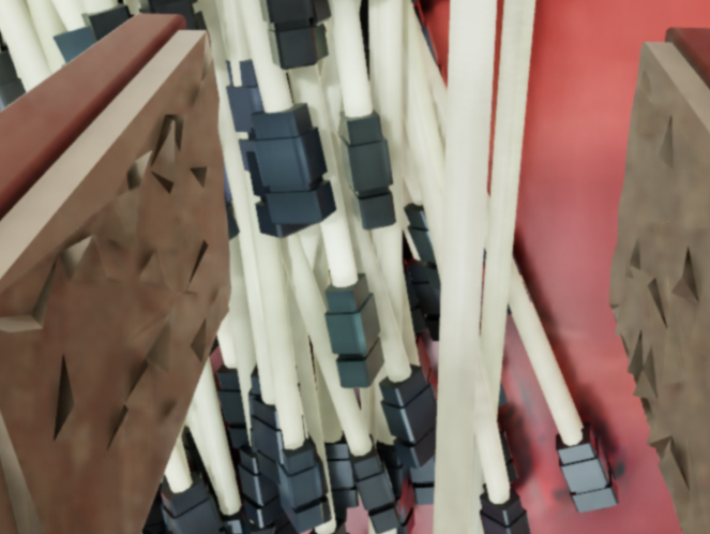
lens-to-spot at <409, 484> distance: 25 cm
distance camera to the white rod at <474, 84>: 10 cm
the white rod at <474, 84>–the spot at <343, 118> distance: 7 cm
farther one between the spot at <550, 3> and the spot at <220, 195>: The spot at <550, 3>
depth reading for the spot at <615, 352>: 23 cm
real distance the spot at <550, 3> to the spot at <406, 309>: 7 cm
distance from camera to the spot at <406, 309>: 21 cm
